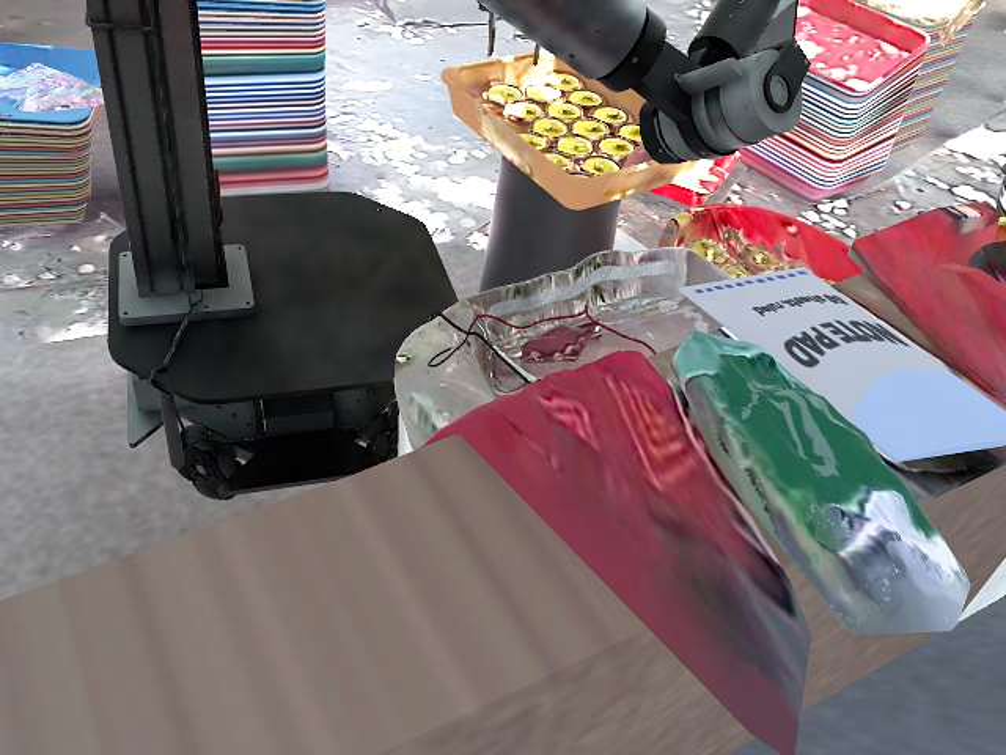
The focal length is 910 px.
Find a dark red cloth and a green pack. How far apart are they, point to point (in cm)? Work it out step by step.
Dark red cloth: pixel (615, 423), depth ≈ 67.3 cm
Green pack: pixel (851, 538), depth ≈ 58.8 cm
Difference in the image plane ≈ 15.8 cm
Depth difference = 67.3 - 58.8 = 8.5 cm
Total distance = √(difference in the image plane² + depth difference²) = √(15.8² + 8.5²) = 17.9 cm
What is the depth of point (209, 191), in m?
1.24
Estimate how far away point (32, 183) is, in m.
1.92
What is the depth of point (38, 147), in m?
1.82
